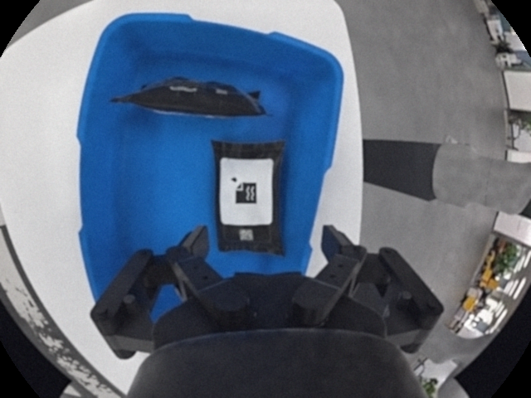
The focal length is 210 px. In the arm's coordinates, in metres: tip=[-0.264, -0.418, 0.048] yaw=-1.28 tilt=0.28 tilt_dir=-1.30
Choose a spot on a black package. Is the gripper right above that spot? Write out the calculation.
Black package: pixel (253, 186)
Where the gripper would land: (246, 208)
Offset right in the image ~ 0.007 m
Offset up in the image ~ 0.025 m
Image right, in the arm's axes = (cos(yaw), sin(yaw)) = (cos(-1.28), sin(-1.28)) = (0.287, -0.958)
Image up, in the arm's axes = (-sin(yaw), cos(yaw)) = (0.958, 0.287)
Move = offset right * image right + offset up * image up = 0.007 * (0.287, -0.958) + 0.025 * (0.958, 0.287) = (0.026, 0.000) m
Goal = tip + move = (-0.264, -0.418) + (0.026, 0.000) = (-0.238, -0.418) m
Distance to move = sqrt(0.026**2 + 0.000**2) = 0.026 m
Lined up (within 0.02 m)? 0.026 >= 0.02, so no
